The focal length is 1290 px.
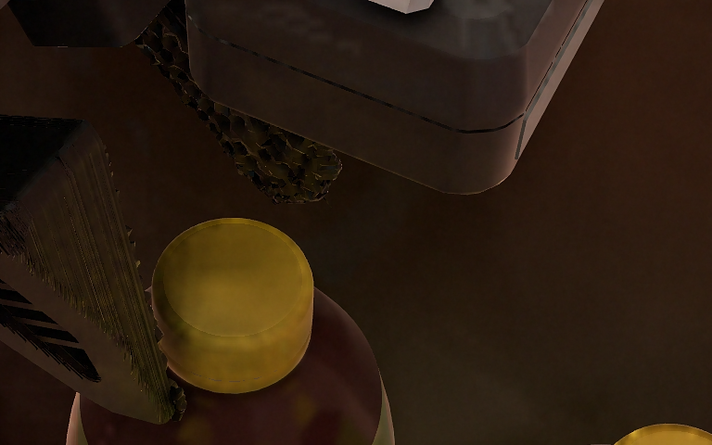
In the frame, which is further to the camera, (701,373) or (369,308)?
(369,308)

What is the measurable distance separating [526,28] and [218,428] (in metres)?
0.14

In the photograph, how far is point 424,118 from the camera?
0.454 ft

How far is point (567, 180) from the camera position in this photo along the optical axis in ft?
1.06

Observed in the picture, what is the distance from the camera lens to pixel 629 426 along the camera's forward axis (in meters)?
0.39

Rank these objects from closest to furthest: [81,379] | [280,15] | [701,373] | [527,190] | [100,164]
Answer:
[280,15] < [100,164] < [81,379] < [527,190] < [701,373]

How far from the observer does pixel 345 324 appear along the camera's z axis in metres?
0.27

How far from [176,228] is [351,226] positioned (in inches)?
2.81

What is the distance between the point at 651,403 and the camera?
376mm

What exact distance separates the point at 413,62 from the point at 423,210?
22.2 cm

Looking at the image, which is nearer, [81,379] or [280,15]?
[280,15]

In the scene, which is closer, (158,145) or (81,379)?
(81,379)

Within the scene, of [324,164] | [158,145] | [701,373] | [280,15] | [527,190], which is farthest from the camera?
[158,145]

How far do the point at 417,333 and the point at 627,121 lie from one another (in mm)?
125

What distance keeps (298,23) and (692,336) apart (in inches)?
9.27

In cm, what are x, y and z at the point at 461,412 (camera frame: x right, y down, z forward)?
(3.5, 6.2, 42.4)

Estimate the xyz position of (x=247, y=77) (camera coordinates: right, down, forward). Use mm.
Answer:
(-12, -16, 146)

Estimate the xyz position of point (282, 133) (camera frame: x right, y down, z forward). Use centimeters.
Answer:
(-1.4, -1.7, 25.1)

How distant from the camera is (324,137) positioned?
14.8 centimetres

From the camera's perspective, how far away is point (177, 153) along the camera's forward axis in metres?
0.39

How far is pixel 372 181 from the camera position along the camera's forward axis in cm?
35.5

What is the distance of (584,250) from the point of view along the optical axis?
339mm

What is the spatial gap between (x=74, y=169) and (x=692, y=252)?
0.20m
